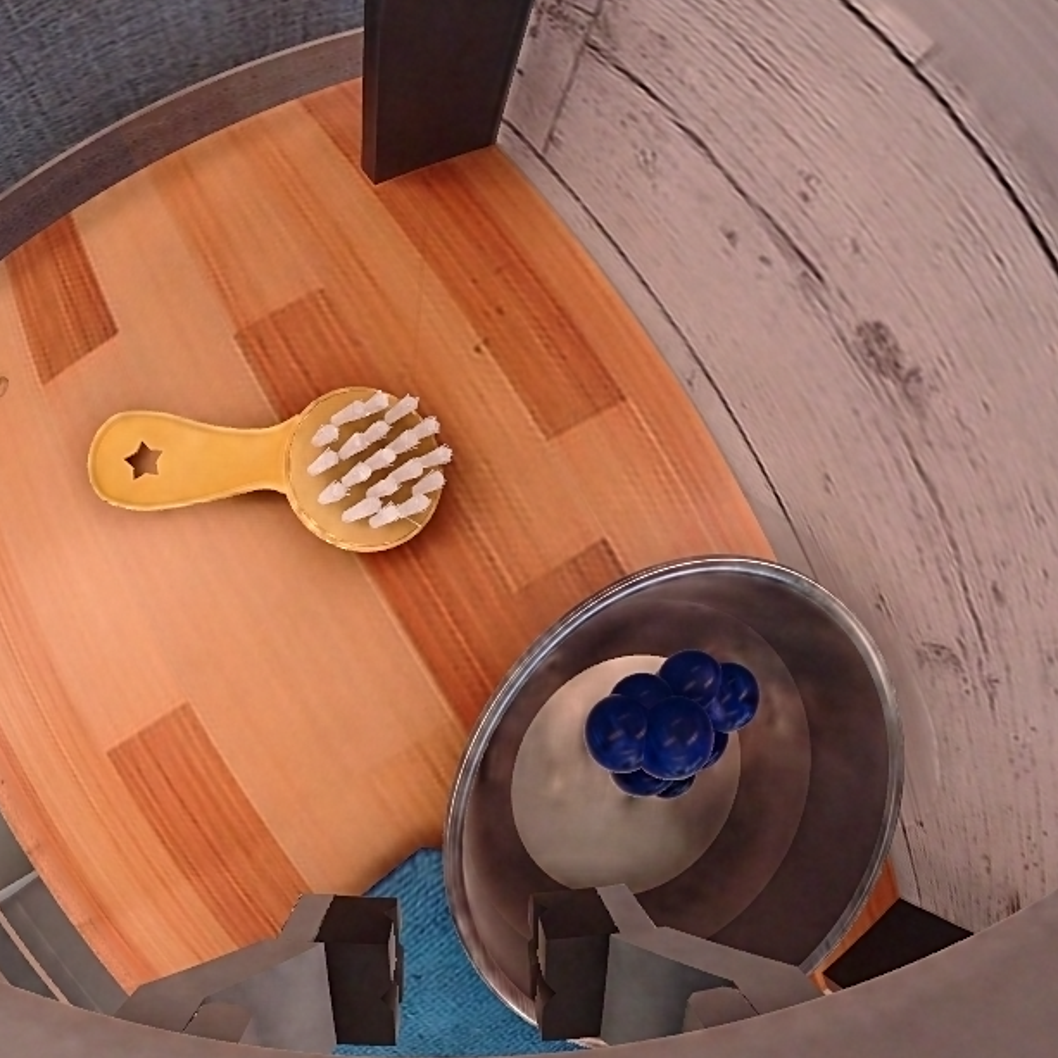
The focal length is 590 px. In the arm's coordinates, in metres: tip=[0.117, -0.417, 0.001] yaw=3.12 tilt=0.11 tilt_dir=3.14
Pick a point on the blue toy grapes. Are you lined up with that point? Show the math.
Blue toy grapes: pixel (622, 727)
Spot straight below the gripper: (451, 880)
Error right in the picture: about 0.039 m
Error up in the picture: about 0.024 m
Picture right, in the arm's axes = (cos(yaw), sin(yaw)) = (cos(3.12), sin(3.12)) = (-1.000, 0.022)
Picture up, in the arm's axes = (-sin(yaw), cos(yaw)) = (-0.022, -1.000)
Move = error right * picture right + error up * picture up = 0.039 * (-1.000, 0.022) + 0.024 * (-0.022, -1.000) = (-0.040, -0.023) m
Target = tip + move = (0.117, -0.417) + (-0.040, -0.023) = (0.077, -0.440) m
Length of the move = sqrt((-0.040)^2 + (-0.023)^2) = 0.046 m
Lined up (within 0.02 m)? 0.046 >= 0.02, so no
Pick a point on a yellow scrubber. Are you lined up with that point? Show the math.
Yellow scrubber: pixel (365, 456)
Spot straight below the gripper: (451, 880)
Error right in the picture: about -0.016 m
Error up in the picture: about 0.088 m
Picture right, in the arm's axes = (cos(yaw), sin(yaw)) = (cos(3.12), sin(3.12)) = (-1.000, 0.022)
Picture up, in the arm's axes = (-sin(yaw), cos(yaw)) = (-0.022, -1.000)
Move = error right * picture right + error up * picture up = -0.016 * (-1.000, 0.022) + 0.088 * (-0.022, -1.000) = (0.014, -0.088) m
Target = tip + move = (0.117, -0.417) + (0.014, -0.088) = (0.131, -0.505) m
Length of the move = sqrt(0.014^2 + (-0.088)^2) = 0.089 m
Lined up (within 0.02 m)? 0.089 >= 0.02, so no
